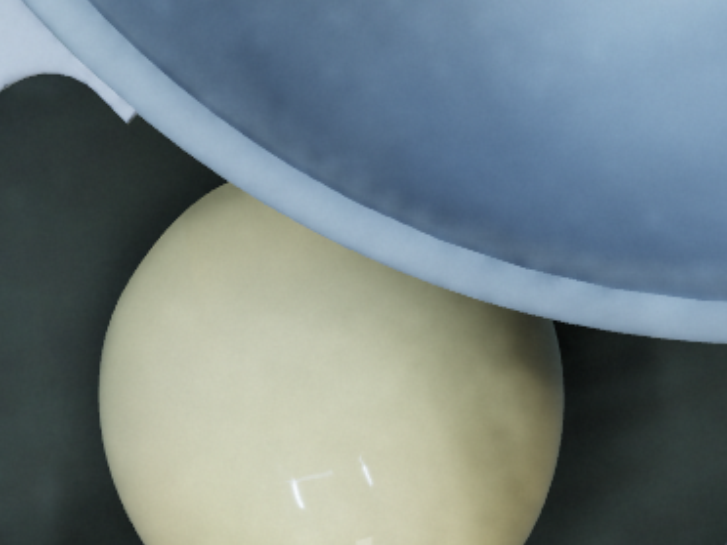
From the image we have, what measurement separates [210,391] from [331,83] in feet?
0.090

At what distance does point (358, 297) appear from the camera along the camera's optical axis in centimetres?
13.1

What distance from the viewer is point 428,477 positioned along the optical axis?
0.415 ft

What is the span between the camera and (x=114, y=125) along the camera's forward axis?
0.149 meters

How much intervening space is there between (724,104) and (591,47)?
1.1 centimetres

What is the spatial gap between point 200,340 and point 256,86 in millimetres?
29

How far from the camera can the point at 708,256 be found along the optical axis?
0.366 feet

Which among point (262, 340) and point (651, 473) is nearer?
point (262, 340)

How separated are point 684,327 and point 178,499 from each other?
48 mm

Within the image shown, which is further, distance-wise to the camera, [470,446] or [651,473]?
[651,473]

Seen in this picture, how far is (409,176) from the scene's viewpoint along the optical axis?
0.368 ft

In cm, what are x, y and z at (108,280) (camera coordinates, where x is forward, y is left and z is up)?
(15.3, 2.4, -0.1)

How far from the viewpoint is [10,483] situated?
0.159 metres

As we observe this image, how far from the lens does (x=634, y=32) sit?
0.136 m

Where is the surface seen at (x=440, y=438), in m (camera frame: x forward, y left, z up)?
(0.127, -0.006, -0.013)

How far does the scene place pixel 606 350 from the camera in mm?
159

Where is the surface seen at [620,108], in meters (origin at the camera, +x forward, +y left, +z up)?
(0.130, -0.020, 0.013)

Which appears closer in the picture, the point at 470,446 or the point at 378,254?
the point at 378,254

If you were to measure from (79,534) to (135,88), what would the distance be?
0.078m

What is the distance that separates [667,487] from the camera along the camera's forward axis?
164mm

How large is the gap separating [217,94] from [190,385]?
36 mm

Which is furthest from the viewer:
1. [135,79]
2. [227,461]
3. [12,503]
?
[12,503]

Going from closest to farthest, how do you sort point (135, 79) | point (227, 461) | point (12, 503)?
point (135, 79) < point (227, 461) < point (12, 503)
